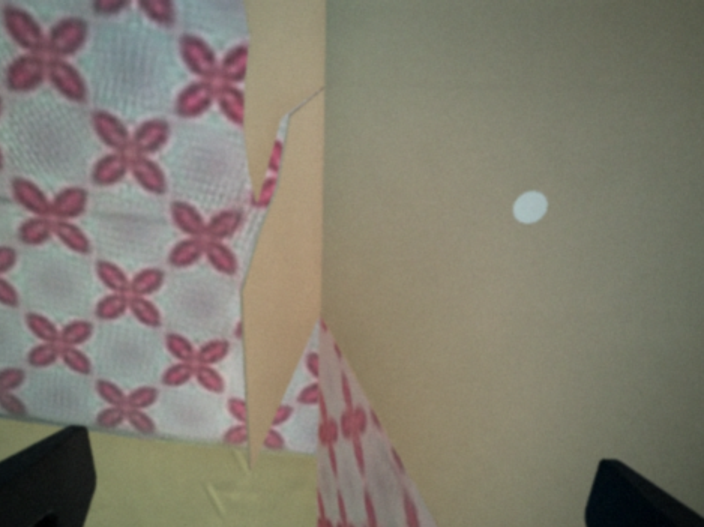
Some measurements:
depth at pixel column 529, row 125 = 147 mm
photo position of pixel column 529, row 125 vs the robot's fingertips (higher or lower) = Higher
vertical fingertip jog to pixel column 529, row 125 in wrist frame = Up by 46 mm
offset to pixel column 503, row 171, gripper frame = Right by 36 mm, then up by 35 mm, then forward by 64 mm
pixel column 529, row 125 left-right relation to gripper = Right
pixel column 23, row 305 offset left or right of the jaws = Left by 87 mm
